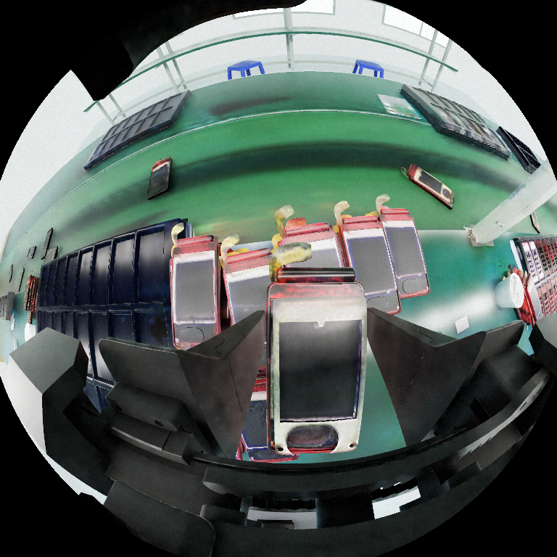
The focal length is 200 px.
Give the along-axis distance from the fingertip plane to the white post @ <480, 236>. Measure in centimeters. That'd be 18.0 centimeters.
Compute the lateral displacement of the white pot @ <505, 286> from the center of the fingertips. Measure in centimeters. Should be 37.7 centimeters right.
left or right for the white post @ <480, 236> Right, I think.
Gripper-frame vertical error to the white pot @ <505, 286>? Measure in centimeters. Go 2.1 centimeters down.
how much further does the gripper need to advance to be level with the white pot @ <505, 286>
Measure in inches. About 4.3 inches along the axis.
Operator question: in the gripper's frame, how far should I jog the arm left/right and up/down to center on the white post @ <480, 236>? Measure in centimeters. Move 35.3 centimeters right and 5.4 centimeters up.
